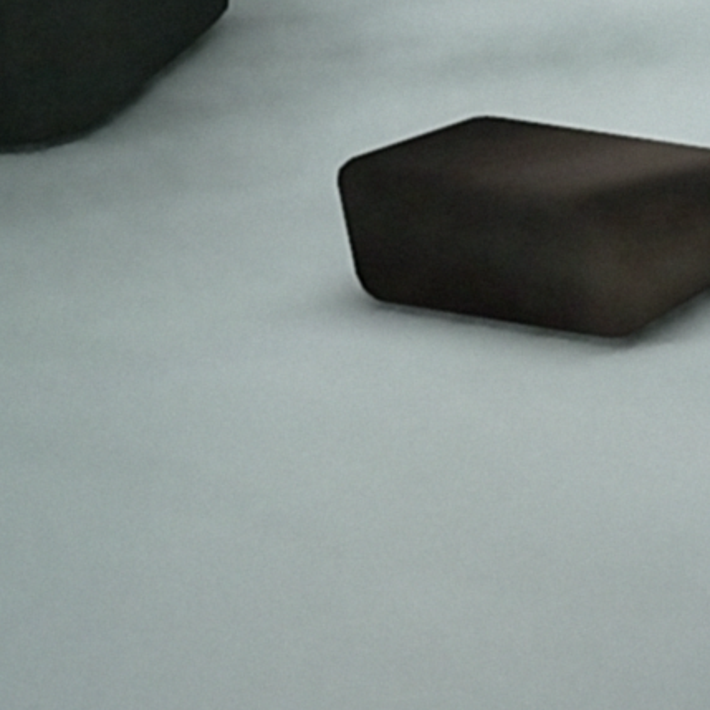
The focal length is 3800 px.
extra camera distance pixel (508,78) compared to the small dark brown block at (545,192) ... 0.163 m.
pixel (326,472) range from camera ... 0.607 m.
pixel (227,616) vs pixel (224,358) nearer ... Pixel (227,616).
